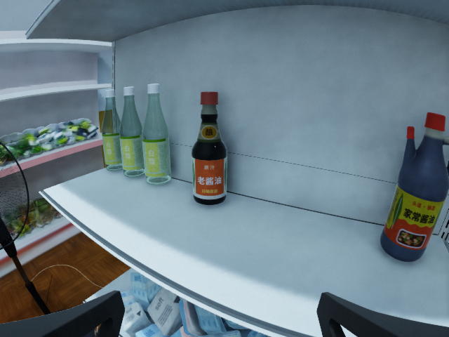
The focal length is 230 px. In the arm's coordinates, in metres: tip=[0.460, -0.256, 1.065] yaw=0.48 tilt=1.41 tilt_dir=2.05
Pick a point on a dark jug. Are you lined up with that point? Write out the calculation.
Dark jug: at (414, 219)
Going straight down, the gripper lands: below the picture
Error right in the picture ≈ 0.266 m
Error up in the picture ≈ 0.125 m
Picture right, in the arm's axes = (cos(yaw), sin(yaw)) = (cos(0.48), sin(0.48)) = (0.887, 0.462)
Picture up, in the arm's axes = (-sin(yaw), cos(yaw)) = (-0.462, 0.887)
Move = error right · picture right + error up · picture up = 0.266 · (0.887, 0.462) + 0.125 · (-0.462, 0.887) = (0.178, 0.234) m
New position = tip + move = (0.460, -0.256) + (0.178, 0.234) = (0.638, -0.022) m
Length of the move = √(0.178² + 0.234²) = 0.294 m
Lined up (within 0.02 m)? 0.294 ≥ 0.02, so no
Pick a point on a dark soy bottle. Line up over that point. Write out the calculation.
Dark soy bottle: at (204, 170)
Going straight down, the gripper lands: below the picture
Error right in the picture ≈ -0.030 m
Error up in the picture ≈ 0.330 m
Picture right, in the arm's axes = (cos(yaw), sin(yaw)) = (cos(0.48), sin(0.48)) = (0.887, 0.462)
Picture up, in the arm's axes = (-sin(yaw), cos(yaw)) = (-0.462, 0.887)
Move = error right · picture right + error up · picture up = -0.030 · (0.887, 0.462) + 0.330 · (-0.462, 0.887) = (-0.179, 0.279) m
New position = tip + move = (0.460, -0.256) + (-0.179, 0.279) = (0.281, 0.023) m
Length of the move = √((-0.179)² + 0.279²) = 0.331 m
Lined up before moving (within 0.02 m)? 0.331 ≥ 0.02, so no
